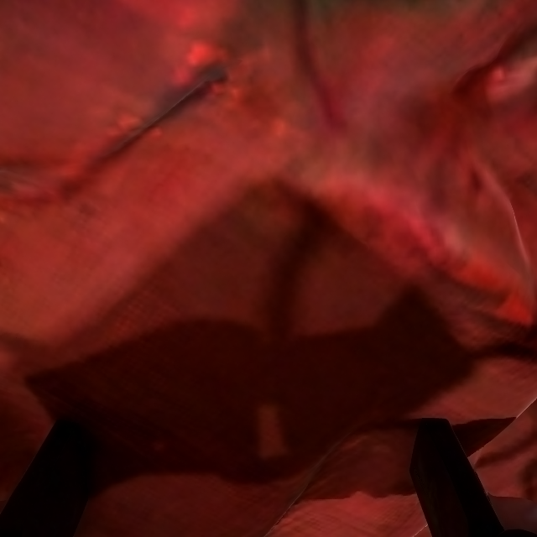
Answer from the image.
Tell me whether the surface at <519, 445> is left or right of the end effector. right
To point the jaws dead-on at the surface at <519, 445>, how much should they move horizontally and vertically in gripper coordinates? right 8.9 cm and down 2.5 cm
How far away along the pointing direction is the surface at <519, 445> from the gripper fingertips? 1.1 cm
